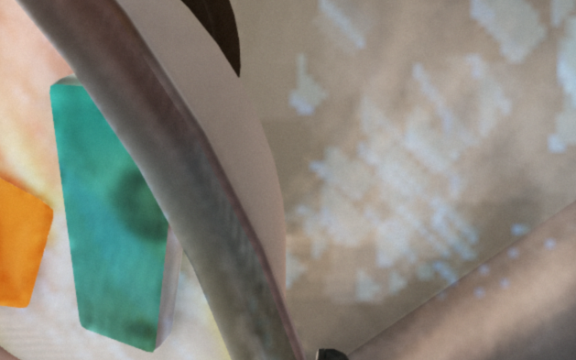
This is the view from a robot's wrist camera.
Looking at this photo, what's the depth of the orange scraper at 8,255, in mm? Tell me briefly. Around 162mm.
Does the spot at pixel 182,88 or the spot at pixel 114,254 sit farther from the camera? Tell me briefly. It's the spot at pixel 114,254.
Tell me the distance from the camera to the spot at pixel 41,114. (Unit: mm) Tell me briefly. Roughly 143mm from the viewpoint.
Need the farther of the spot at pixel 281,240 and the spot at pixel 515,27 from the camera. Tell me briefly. Looks like the spot at pixel 515,27.
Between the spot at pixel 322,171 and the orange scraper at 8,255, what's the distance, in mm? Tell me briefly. approx 96mm
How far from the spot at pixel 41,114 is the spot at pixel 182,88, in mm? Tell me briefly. About 78mm apart.
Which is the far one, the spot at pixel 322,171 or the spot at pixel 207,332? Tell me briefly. The spot at pixel 322,171 is further.
